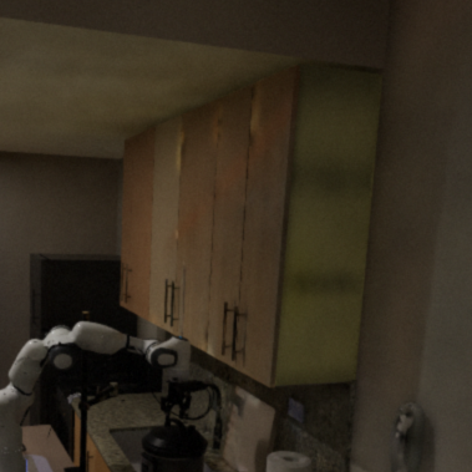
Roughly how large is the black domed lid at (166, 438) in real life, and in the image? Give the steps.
Real span ≈ 26.1 cm
Opposite edges: (142, 438), (205, 438)
Span in pixels = 205 - 142 = 63 px
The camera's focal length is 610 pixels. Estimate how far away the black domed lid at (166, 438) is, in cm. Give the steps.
Depth = focal length × real span / span in pixels = 610 × 26.1 / 63 = 252.7 cm
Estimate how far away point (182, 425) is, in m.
2.507
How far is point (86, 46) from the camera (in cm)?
181.4
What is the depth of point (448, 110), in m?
1.687
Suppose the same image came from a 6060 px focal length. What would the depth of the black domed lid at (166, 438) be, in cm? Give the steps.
Depth = focal length × real span / span in pixels = 6060 × 26.1 / 63 = 2510.6 cm
